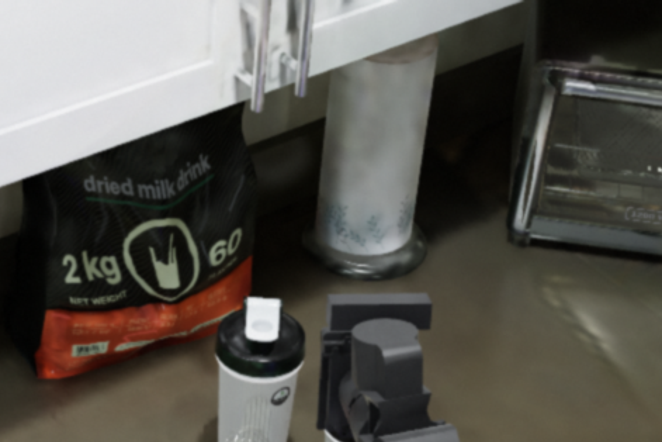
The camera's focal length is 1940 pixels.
Prompt: How far does the lid @ (274, 341) lie from the point of view of this shot?
Response: approx. 2.00 meters

Prompt: How far does the white paper towel roll lie from the point of view of this shot?
Response: approx. 2.41 meters

Prompt: How far does the bigger cup @ (260, 420) lie from the point of view of this shot?
Response: approx. 2.06 meters

Prompt: Measure the width of the lid @ (274, 341) from the image.
Response: approx. 0.09 meters

